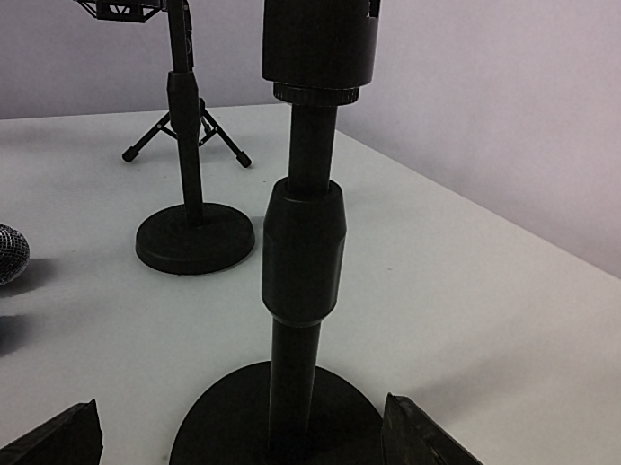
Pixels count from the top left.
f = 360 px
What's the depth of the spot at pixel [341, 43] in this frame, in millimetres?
72
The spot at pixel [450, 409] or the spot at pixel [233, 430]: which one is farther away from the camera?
spot at pixel [450, 409]
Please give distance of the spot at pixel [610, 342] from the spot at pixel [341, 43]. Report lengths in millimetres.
312
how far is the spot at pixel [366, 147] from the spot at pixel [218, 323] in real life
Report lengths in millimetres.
454
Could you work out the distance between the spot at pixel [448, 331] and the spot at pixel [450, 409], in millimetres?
65
